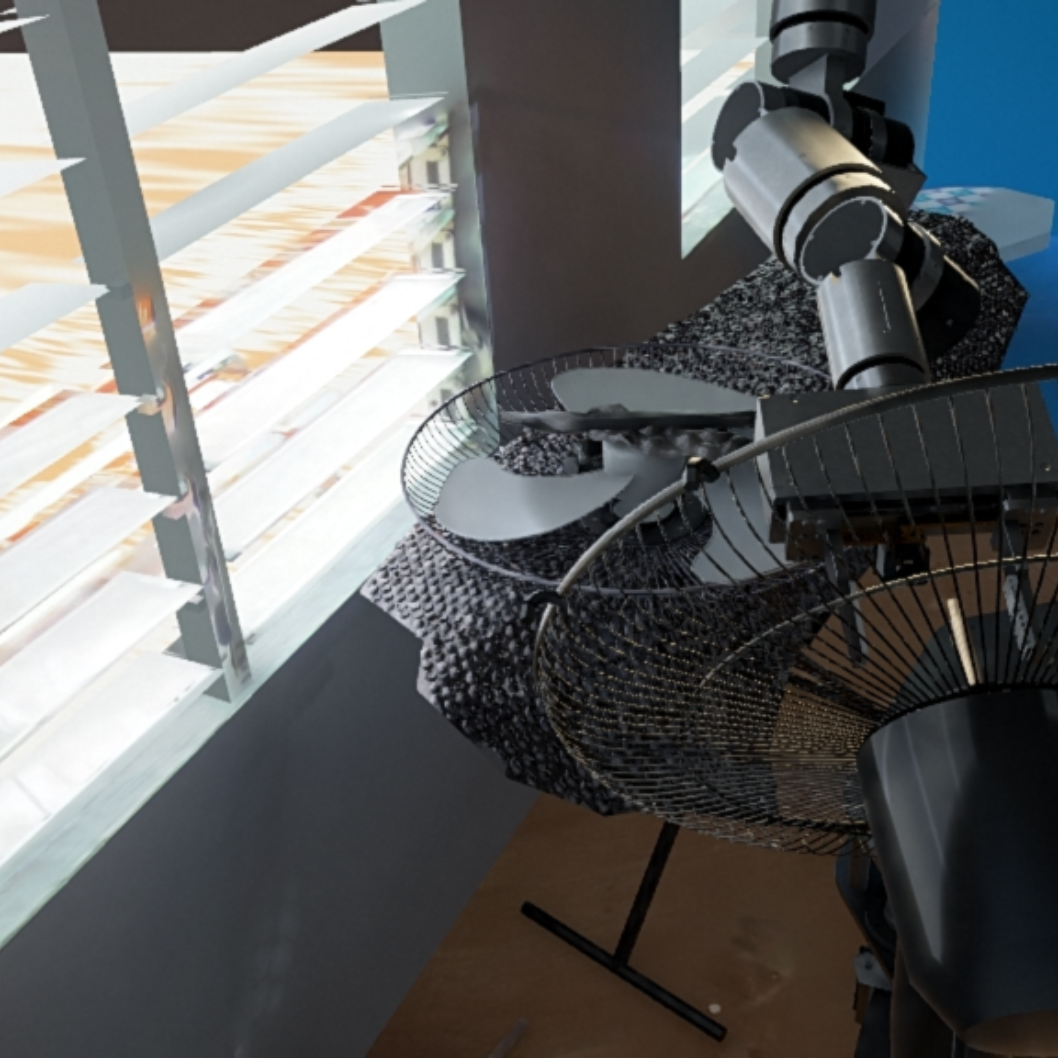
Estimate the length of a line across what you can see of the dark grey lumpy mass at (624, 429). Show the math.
True size: about 20.9 cm
Edges: (507, 423), (743, 436)
Apparent size = sqrt((743 - 507)^2 + (436 - 423)^2) = 236 px
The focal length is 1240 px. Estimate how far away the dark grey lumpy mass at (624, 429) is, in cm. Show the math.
Depth = focal length * true size / apparent size = 1240 * 20.9 / 236 = 109.8 cm
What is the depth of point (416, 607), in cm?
106.6
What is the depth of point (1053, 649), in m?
1.47
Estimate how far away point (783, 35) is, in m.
1.01
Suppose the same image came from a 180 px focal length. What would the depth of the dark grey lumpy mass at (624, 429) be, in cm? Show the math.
Depth = focal length * true size / apparent size = 180 * 20.9 / 236 = 15.9 cm
